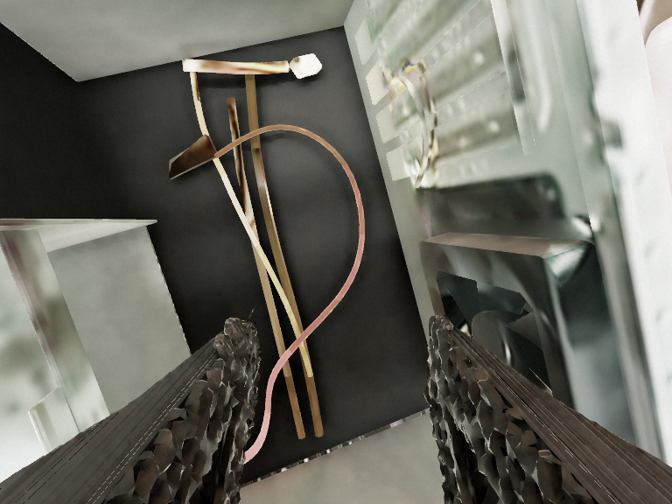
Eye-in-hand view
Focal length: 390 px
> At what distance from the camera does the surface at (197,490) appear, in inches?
roughly 2.5 inches
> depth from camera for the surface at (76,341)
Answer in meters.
roughly 0.099 meters
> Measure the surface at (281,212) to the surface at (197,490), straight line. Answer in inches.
roughly 6.5 inches
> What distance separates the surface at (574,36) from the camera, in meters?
roughly 0.083 meters
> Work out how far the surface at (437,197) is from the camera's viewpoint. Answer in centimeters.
roughly 17.0 centimeters
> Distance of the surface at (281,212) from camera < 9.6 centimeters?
no
